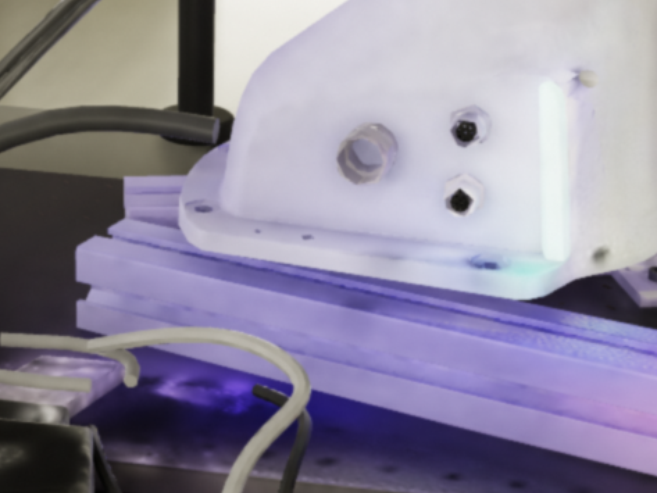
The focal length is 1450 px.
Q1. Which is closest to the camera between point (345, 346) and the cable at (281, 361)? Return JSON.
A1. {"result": "cable at (281, 361)"}

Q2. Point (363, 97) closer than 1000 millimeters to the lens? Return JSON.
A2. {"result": true}

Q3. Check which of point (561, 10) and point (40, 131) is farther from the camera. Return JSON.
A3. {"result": "point (40, 131)"}

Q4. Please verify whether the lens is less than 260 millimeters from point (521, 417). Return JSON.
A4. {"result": false}

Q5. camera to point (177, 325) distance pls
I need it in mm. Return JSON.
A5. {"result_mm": 640}

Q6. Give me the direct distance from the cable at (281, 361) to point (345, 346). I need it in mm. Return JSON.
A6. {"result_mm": 135}

